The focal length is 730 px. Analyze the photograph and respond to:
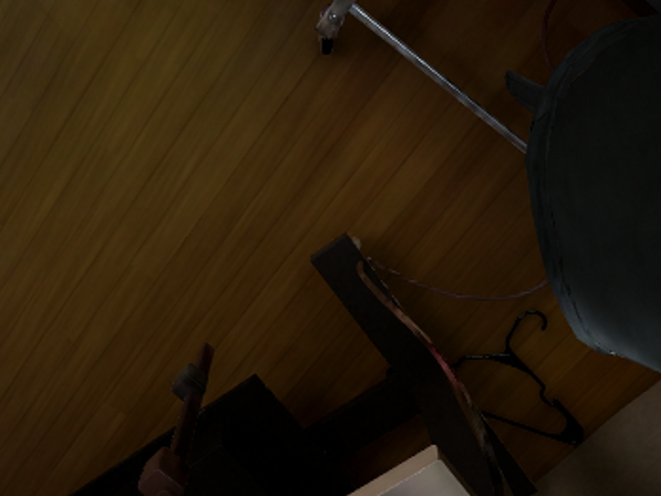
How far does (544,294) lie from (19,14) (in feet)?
3.415

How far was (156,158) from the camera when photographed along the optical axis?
1.263 m

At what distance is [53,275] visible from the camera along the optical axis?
4.295 feet

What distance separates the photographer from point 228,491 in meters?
1.208

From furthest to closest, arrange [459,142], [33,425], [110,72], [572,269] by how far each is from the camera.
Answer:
[33,425]
[459,142]
[110,72]
[572,269]

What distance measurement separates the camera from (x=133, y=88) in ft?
4.026

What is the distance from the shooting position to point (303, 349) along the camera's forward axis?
54.67 inches

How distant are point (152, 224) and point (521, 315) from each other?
2.300 ft

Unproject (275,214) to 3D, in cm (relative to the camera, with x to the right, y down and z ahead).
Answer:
(-10.0, -5.9, 130.9)

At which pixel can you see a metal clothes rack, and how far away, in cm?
(332,25), 111.0 cm

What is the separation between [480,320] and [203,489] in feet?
1.959

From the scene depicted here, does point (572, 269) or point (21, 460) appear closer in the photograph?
point (572, 269)

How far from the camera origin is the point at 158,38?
1209 millimetres

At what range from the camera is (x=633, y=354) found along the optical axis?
0.323 m

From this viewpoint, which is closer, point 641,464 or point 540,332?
point 641,464

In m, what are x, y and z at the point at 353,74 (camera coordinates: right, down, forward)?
(0.034, -0.287, 1.251)

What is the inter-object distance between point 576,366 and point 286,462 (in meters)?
0.583

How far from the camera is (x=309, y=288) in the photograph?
135.4 centimetres
